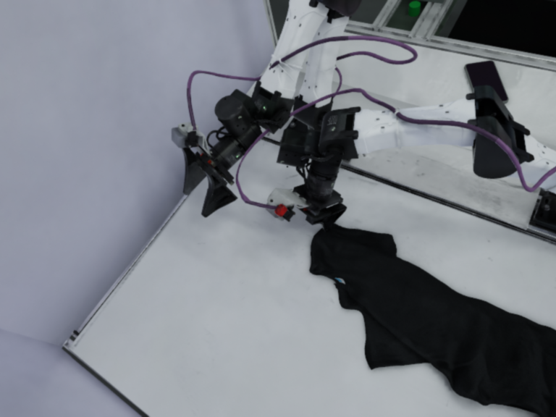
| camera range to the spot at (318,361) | 79.7 centimetres. |
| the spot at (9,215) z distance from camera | 70.6 centimetres. |
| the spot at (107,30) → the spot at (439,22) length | 93.8 centimetres. |
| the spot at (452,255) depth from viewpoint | 85.5 centimetres. |
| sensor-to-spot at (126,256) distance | 102.3 centimetres. |
